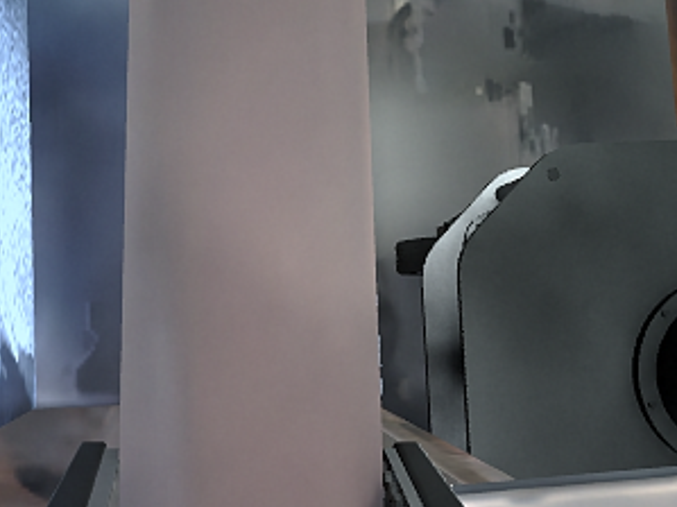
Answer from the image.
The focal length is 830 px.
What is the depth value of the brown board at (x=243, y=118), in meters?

0.153

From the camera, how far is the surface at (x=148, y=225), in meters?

0.146

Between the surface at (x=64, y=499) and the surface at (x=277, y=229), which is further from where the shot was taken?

surface at (x=277, y=229)

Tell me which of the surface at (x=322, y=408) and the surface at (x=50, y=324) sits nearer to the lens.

surface at (x=322, y=408)

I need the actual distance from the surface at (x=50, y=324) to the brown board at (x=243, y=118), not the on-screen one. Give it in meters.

0.184

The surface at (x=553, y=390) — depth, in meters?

0.854

